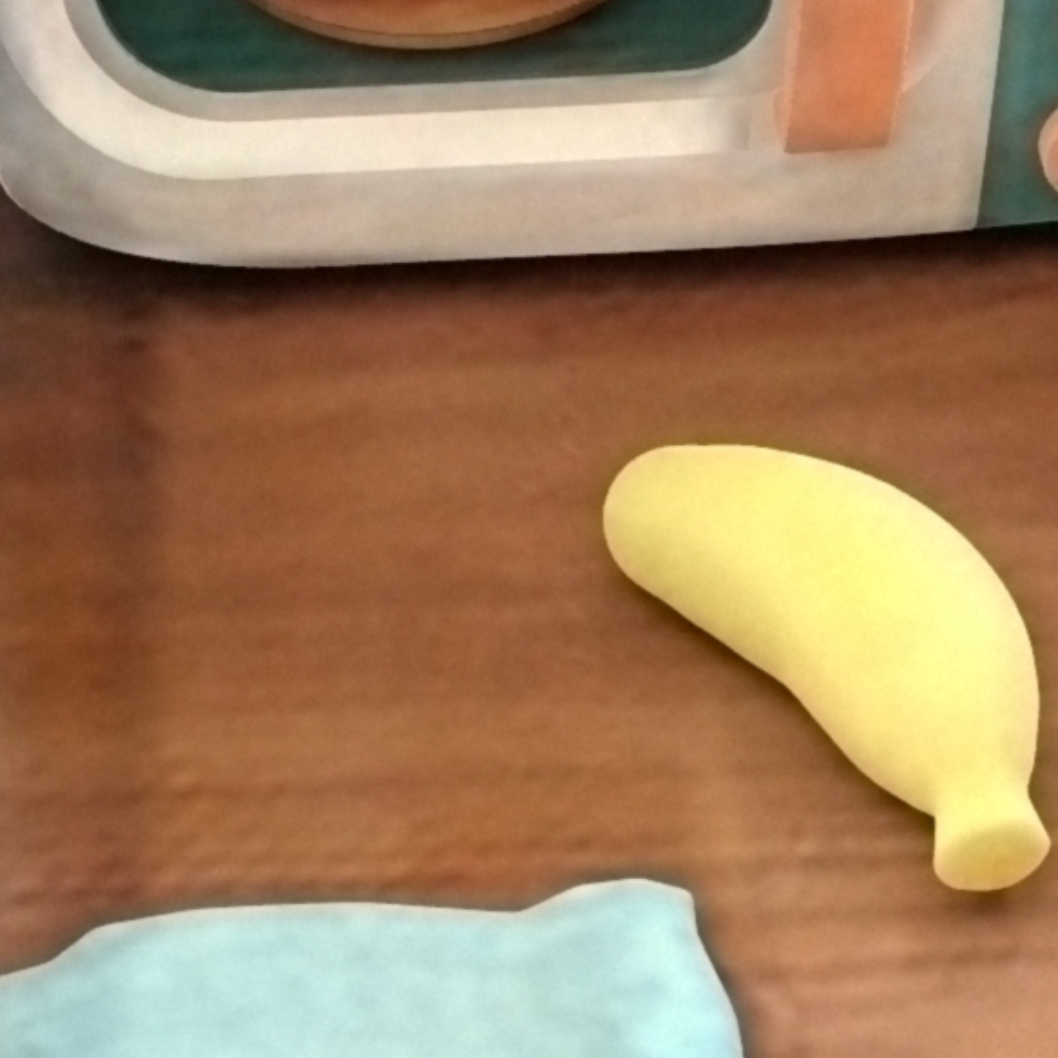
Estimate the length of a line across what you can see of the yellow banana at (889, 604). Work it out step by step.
Physical span: about 3.5 cm
Edge pixels: (798, 699), (959, 533)
Span in pixels = sqrt((959 - 798)^2 + (699 - 533)^2) = 231 px
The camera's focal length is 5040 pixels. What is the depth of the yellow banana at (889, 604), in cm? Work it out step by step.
Distance = focal length * physical span / span in pixels = 5040 * 3.5 / 231 = 76.4 cm
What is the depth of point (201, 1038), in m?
0.679
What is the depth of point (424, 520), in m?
0.769
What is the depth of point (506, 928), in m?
0.694
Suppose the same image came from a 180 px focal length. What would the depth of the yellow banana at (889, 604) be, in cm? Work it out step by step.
Distance = focal length * physical span / span in pixels = 180 * 3.5 / 231 = 2.7 cm
